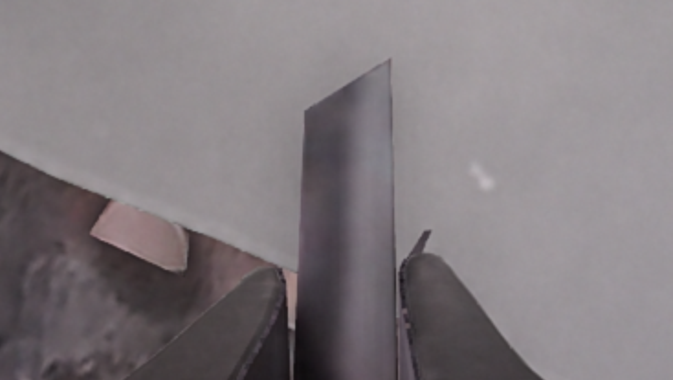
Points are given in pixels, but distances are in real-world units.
1. Determine the distance from point (437, 257) to point (211, 204).
roughly 6 cm
2. camera to point (437, 257) distance pls
roughly 10 cm
3. Between point (96, 215) and point (120, 347), how far is it?
roughly 7 cm
4. Tell me how much more distant point (96, 215) is than point (457, 100).
roughly 37 cm
